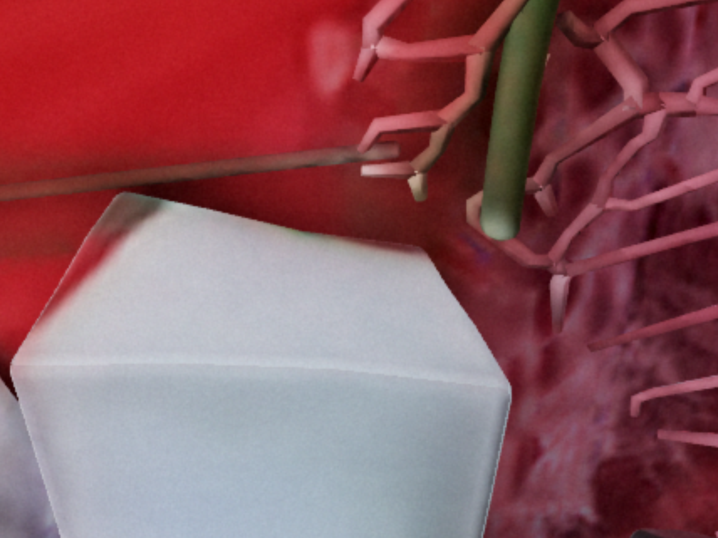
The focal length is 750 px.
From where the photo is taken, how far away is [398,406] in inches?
2.91

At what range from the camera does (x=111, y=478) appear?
0.078 m

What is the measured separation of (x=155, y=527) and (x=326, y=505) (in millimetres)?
19

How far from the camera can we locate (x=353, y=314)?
0.084 metres

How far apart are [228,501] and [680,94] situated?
76 mm

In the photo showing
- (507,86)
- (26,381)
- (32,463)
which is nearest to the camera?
(26,381)

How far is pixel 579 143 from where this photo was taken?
0.105 metres

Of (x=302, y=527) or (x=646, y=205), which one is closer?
(x=302, y=527)

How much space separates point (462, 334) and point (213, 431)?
29 mm

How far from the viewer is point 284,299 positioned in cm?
8.5

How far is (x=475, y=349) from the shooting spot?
8.0 centimetres

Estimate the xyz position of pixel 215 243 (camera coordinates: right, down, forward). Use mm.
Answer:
(-19, -3, 99)

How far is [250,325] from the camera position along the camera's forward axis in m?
0.078

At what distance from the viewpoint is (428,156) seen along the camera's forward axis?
0.106 meters

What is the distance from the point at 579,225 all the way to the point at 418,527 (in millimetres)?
54

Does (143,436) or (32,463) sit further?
(32,463)

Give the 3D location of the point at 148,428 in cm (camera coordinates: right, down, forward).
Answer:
(-2.1, 1.6, 7.5)
